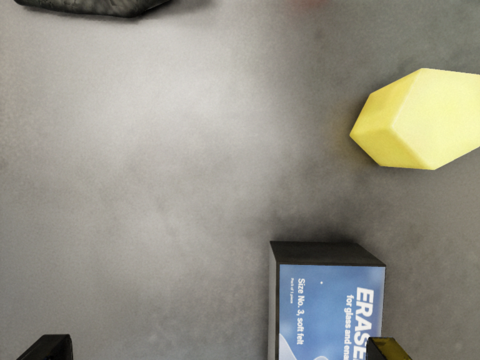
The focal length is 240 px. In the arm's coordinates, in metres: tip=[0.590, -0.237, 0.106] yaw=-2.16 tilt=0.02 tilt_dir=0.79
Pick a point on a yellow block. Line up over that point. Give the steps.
Yellow block: at (444, 104)
Going straight down, the gripper lands at: (232, 256)
Gap right in the image ~ 0.087 m
Gap up in the image ~ 0.081 m
Image right, in the arm's axes = (cos(yaw), sin(yaw)) = (cos(-2.16), sin(-2.16)) = (-0.556, -0.831)
Image up, in the arm's axes = (-sin(yaw), cos(yaw)) = (0.831, -0.556)
Move = gap right * image right + gap up * image up = 0.087 * (-0.556, -0.831) + 0.081 * (0.831, -0.556) = (0.019, -0.117) m
Goal = tip + move = (0.590, -0.237) + (0.019, -0.117) = (0.609, -0.354) m
Distance to move = sqrt(0.019**2 + (-0.117)**2) = 0.119 m
Lined up to begin with (within 0.02 m)? 0.119 >= 0.02, so no
